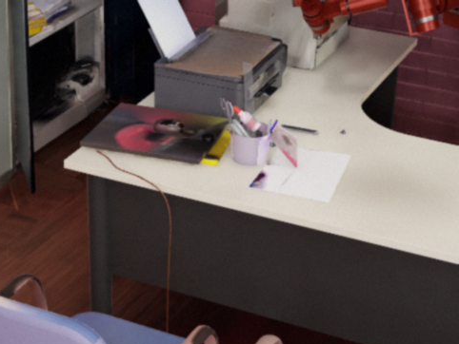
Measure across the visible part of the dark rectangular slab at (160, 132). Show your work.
Real size ≈ 37.6 cm
Edge pixels: (98, 124), (216, 141)
Size in pixels = sqrt((216 - 98)^2 + (141 - 124)^2) = 119 px
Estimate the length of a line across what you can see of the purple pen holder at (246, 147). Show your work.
Real size ≈ 11.0 cm
Edge pixels: (231, 145), (269, 143)
Size in pixels = sqrt((269 - 231)^2 + (145 - 143)^2) = 38 px
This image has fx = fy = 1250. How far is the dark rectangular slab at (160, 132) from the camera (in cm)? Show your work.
Distance from the camera = focal length * real size / size in pixels = 1250 * 37.6 / 119 = 395.0 cm
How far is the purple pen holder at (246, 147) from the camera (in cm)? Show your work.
Distance from the camera = focal length * real size / size in pixels = 1250 * 11.0 / 38 = 361.8 cm
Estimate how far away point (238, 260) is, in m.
3.634
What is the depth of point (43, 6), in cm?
529.7
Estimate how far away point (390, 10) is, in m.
5.031
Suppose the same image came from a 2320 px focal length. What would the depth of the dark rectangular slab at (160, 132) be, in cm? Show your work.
Distance from the camera = focal length * real size / size in pixels = 2320 * 37.6 / 119 = 733.0 cm
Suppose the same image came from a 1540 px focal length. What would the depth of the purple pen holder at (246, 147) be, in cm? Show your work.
Distance from the camera = focal length * real size / size in pixels = 1540 * 11.0 / 38 = 445.8 cm
